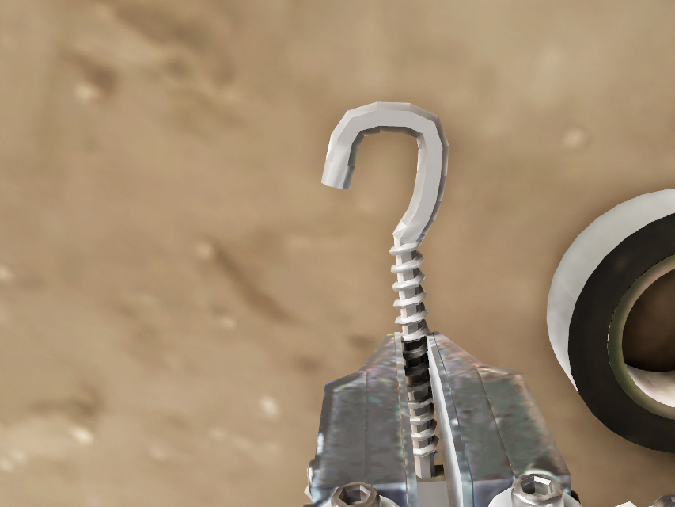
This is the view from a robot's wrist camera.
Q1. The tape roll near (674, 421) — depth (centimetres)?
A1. 14.8 cm

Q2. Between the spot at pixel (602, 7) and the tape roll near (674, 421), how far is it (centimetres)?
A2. 9.3 cm

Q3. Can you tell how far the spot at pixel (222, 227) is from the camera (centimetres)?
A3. 16.0 cm

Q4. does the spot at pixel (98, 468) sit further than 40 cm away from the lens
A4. No

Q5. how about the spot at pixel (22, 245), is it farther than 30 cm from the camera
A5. No

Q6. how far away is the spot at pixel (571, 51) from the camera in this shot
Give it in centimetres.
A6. 14.5 cm

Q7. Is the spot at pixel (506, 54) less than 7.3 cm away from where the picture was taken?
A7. No

